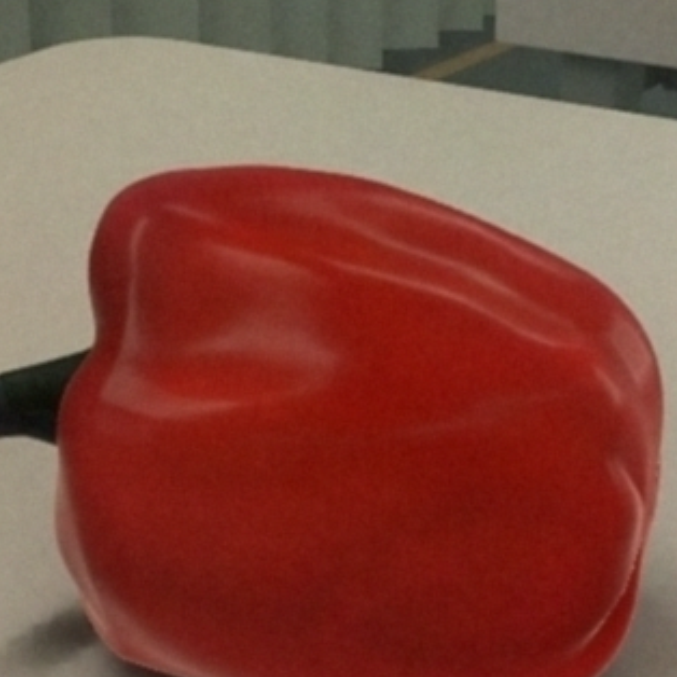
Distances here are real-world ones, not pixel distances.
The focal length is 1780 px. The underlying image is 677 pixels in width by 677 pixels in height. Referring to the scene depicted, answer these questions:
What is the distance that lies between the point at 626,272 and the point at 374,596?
0.181 meters

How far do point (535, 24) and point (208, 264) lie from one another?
45.4cm

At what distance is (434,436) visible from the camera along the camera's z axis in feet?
0.695

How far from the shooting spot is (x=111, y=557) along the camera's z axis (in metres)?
0.213

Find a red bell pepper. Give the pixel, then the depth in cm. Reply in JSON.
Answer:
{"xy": [421, 505], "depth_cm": 21.3}

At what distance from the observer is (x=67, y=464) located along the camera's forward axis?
215mm

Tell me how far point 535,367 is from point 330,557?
34mm

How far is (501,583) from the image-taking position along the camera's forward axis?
0.220m

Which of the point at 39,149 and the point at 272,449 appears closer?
the point at 272,449

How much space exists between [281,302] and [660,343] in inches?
5.74

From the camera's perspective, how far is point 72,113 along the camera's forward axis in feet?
1.624

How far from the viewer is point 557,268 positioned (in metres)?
0.234

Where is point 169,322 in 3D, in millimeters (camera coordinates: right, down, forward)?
(-21, -2, 219)

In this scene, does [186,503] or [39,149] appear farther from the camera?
[39,149]

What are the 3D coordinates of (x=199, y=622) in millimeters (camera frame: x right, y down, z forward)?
(-17, 35, 215)

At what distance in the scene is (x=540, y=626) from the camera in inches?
8.75

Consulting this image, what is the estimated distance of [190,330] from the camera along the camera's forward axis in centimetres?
21.8
